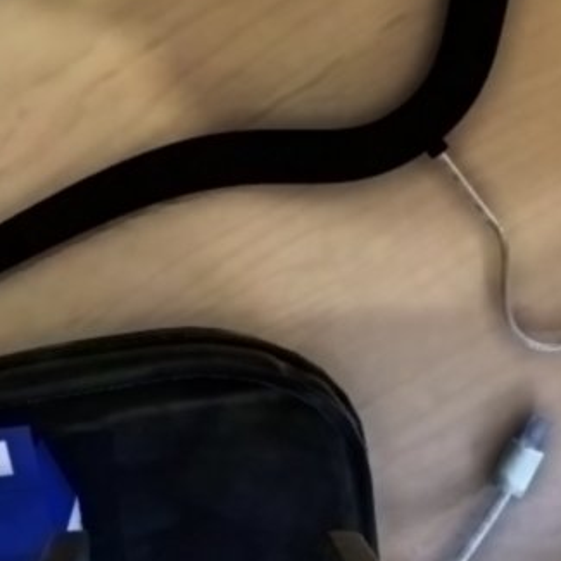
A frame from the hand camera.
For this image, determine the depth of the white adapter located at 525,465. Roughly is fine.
approximately 11 inches

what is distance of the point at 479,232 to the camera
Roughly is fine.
approximately 11 inches

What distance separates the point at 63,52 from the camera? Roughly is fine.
approximately 10 inches

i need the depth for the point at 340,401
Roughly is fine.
approximately 10 inches

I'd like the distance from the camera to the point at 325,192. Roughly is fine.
approximately 11 inches

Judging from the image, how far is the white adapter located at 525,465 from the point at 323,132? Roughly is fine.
approximately 5 inches

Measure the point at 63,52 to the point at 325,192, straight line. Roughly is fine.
approximately 4 inches

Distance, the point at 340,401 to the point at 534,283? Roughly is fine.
approximately 3 inches

